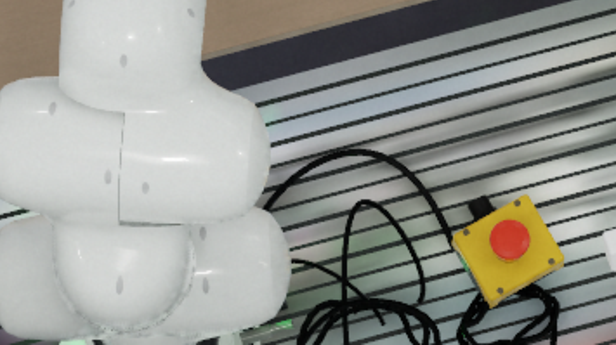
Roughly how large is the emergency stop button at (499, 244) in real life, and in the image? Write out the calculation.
True size ~ 8.4 cm
Opposite edges: (463, 265), (543, 219)
Size in pixels = sqrt((543 - 463)**2 + (265 - 219)**2) = 92 px
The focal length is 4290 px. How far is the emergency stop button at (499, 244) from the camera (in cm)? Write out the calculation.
Distance from the camera = focal length * true size / size in pixels = 4290 * 8.4 / 92 = 391.7 cm
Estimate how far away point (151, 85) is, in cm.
327.0
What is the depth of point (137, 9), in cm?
324.9
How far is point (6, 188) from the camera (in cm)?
330.0
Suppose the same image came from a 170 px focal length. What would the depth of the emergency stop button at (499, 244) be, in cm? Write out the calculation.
Distance from the camera = focal length * true size / size in pixels = 170 * 8.4 / 92 = 15.5 cm
